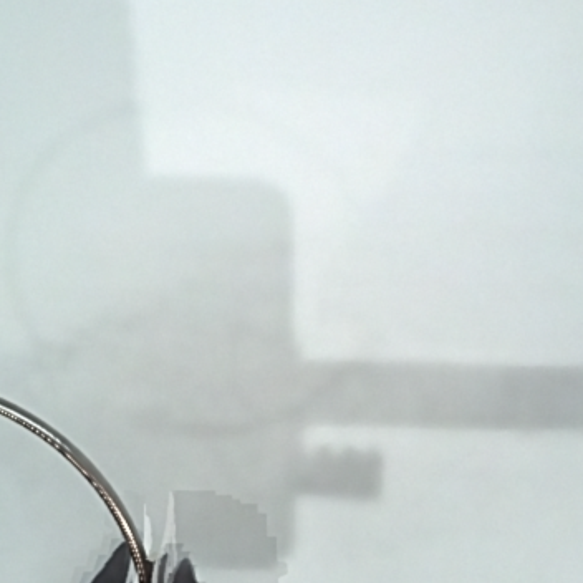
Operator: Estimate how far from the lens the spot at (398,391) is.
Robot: Depth: 0.144 m.
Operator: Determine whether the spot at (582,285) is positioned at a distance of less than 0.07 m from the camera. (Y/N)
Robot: N.
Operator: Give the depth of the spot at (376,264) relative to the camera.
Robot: Maybe 0.137 m.
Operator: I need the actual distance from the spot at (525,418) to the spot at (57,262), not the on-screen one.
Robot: Best guess: 0.074 m.
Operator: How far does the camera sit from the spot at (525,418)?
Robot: The depth is 0.145 m.
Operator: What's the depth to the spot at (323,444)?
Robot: Roughly 0.147 m from the viewpoint.
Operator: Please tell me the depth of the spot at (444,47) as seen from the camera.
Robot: The camera is 0.127 m from the spot at (444,47).
